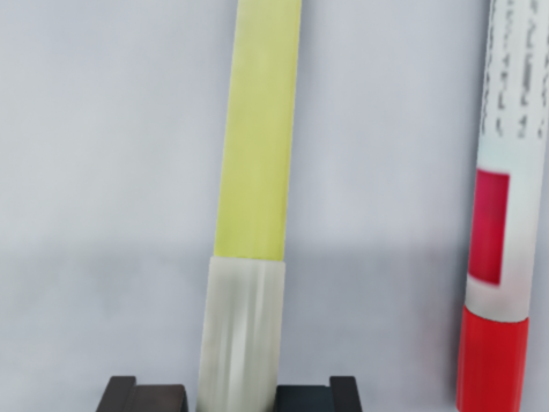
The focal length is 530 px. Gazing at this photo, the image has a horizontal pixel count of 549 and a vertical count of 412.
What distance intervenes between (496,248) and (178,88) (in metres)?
0.089

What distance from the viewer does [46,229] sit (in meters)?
0.145

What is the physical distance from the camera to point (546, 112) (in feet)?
0.411

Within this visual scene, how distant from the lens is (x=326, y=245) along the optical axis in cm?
14.7

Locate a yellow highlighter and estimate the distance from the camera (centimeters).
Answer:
[246,196], 10.4 centimeters

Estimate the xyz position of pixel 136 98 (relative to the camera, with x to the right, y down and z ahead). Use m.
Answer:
(-0.036, -0.028, 0.137)

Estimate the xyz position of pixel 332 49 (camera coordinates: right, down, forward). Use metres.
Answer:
(0.015, -0.041, 0.134)

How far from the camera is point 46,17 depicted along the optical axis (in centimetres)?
13.1

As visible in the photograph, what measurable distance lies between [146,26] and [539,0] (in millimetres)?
94

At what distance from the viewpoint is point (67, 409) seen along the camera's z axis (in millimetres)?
157

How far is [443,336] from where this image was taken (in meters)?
0.153

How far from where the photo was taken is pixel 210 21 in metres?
0.132

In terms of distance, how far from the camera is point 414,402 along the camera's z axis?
0.517 ft
